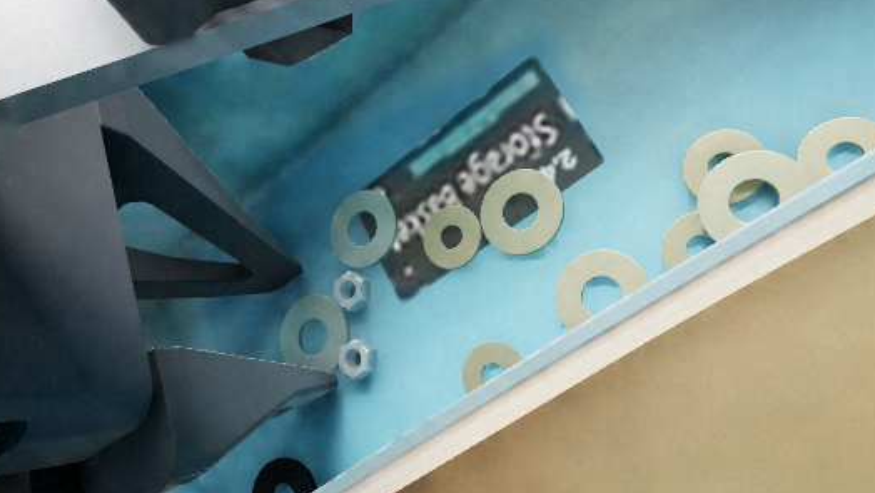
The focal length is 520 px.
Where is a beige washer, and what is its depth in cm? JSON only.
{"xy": [491, 214], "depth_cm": 13.8}
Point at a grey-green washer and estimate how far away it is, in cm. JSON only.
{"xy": [368, 259], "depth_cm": 15.2}
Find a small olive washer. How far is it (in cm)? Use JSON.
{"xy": [433, 248], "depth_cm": 14.4}
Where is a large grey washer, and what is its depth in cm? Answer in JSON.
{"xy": [331, 311], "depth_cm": 15.5}
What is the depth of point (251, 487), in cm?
16.0
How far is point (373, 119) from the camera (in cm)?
16.0
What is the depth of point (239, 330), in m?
0.171
